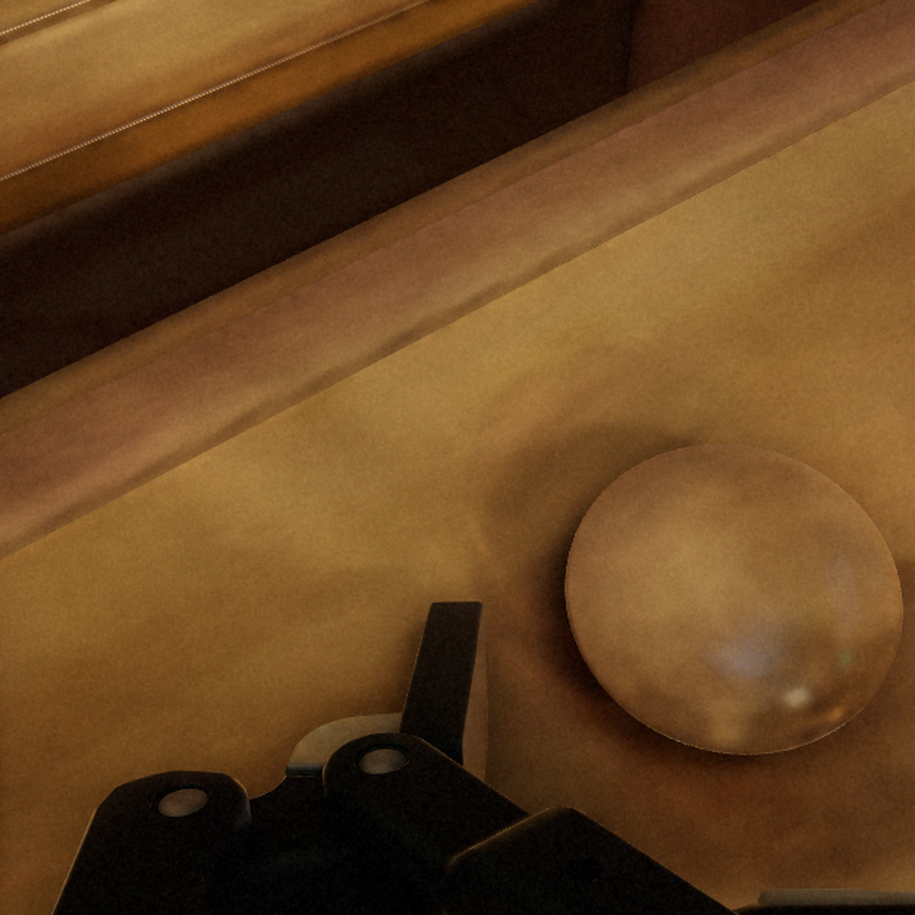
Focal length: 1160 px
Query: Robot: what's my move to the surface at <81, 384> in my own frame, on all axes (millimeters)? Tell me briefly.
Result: Estimate: 128 millimeters left, 18 millimeters up and 70 millimeters forward.
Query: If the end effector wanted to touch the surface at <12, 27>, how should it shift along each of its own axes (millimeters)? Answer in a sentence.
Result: The hand-frame displacement from the fingertips to the surface at <12, 27> is 131 millimeters left, 82 millimeters up and 72 millimeters forward.
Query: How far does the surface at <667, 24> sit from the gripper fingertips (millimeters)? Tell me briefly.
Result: Close to 403 millimeters.
